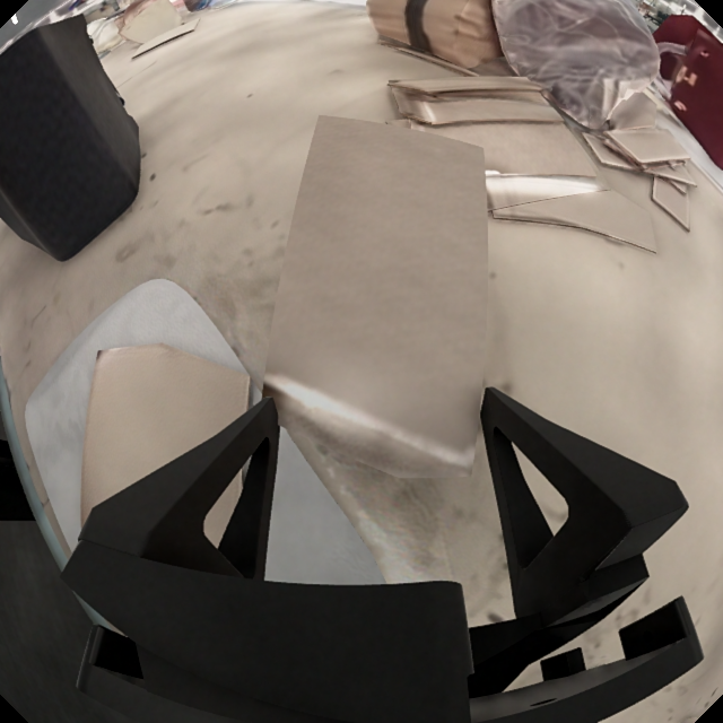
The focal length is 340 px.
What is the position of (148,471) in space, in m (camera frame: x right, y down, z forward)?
(-0.135, 0.070, 0.178)

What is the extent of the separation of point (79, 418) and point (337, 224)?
243 millimetres

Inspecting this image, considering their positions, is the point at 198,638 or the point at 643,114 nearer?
the point at 198,638

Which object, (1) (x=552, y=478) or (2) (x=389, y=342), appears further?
(2) (x=389, y=342)

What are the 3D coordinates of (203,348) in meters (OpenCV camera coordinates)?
(-0.107, -0.009, 0.212)

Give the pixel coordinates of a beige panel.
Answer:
[403, 255]

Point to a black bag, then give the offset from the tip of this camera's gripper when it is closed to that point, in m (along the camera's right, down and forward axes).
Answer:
(61, 211), offset (-0.296, -0.160, 0.092)

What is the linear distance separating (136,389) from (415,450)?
0.192 m

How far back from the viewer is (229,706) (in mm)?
24

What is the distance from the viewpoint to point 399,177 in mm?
155

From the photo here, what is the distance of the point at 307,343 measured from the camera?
0.130 meters

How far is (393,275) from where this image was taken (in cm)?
13.7

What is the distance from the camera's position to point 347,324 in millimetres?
131

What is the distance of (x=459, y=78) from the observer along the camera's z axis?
0.277 m

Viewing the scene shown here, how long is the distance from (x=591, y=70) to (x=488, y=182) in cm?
25.1

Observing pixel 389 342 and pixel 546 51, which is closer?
pixel 389 342

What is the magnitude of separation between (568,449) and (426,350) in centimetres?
6.9

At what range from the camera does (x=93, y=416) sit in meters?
0.190

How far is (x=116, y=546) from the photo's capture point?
0.042m
